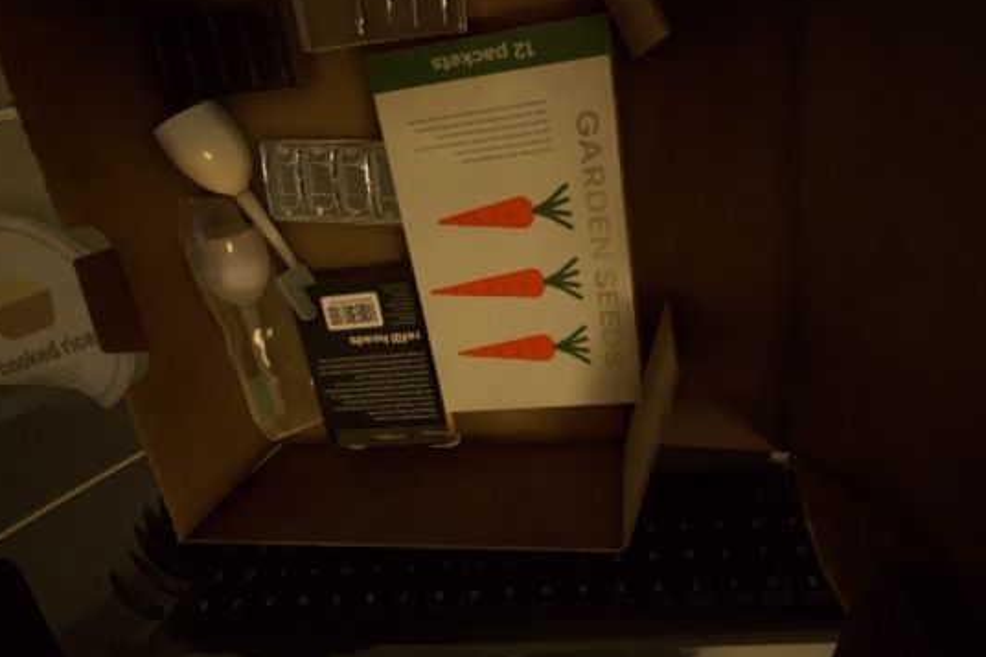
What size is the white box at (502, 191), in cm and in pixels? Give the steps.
True size ≈ 18.6 cm
Edge pixels: (487, 35), (523, 408)
Size in pixels = √((523 − 487)² + (408 − 35)²) = 375 px
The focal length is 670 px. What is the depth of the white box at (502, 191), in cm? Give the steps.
Depth = focal length × true size / size in pixels = 670 × 18.6 / 375 = 33.2 cm
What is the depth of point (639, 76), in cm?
31.9
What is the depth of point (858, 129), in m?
0.267
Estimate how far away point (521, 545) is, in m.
0.331
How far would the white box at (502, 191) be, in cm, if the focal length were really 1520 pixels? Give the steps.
Depth = focal length × true size / size in pixels = 1520 × 18.6 / 375 = 75.4 cm
